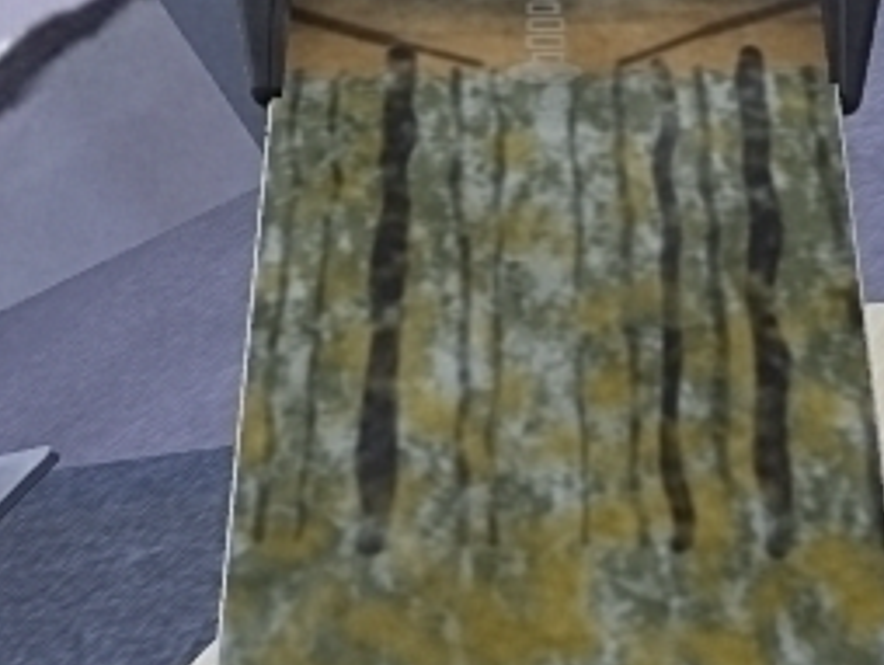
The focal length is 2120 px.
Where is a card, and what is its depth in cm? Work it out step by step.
Pixel: (659, 388)
Edge pixels: (247, 330), (865, 330)
Size in pixels = 865 - 247 = 618 px
True size ≈ 5.4 cm
Depth = focal length × true size / size in pixels = 2120 × 5.4 / 618 = 18.5 cm
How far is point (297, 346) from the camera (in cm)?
18.5
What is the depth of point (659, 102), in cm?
20.1
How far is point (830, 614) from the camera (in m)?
0.167
